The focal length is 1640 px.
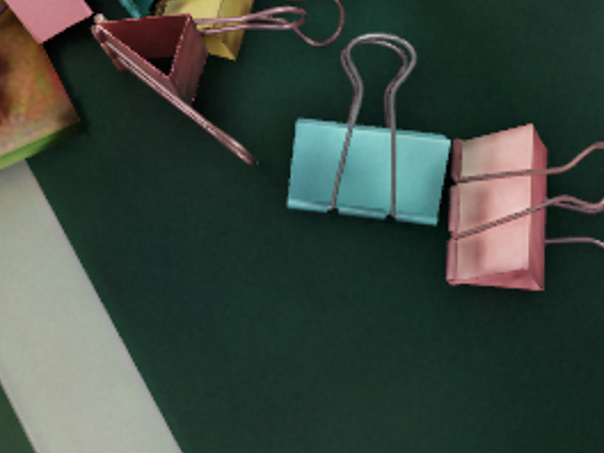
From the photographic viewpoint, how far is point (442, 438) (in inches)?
21.59

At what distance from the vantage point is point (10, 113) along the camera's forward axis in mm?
562

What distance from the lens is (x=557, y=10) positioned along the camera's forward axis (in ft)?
1.988

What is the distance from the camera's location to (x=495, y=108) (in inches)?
23.25

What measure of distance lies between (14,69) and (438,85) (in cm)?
15.1

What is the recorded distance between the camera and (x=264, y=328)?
0.556 metres

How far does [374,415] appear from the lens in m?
0.549

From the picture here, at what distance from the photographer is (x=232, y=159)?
1.891 ft

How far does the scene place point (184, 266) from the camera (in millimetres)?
562

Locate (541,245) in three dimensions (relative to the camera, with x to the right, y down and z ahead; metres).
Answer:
(0.081, 0.007, 0.564)

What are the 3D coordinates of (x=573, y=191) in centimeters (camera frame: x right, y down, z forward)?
(9.5, -1.3, 58.2)

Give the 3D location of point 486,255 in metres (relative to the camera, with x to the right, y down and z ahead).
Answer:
(0.062, 0.010, 0.556)

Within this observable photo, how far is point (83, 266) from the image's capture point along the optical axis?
559mm
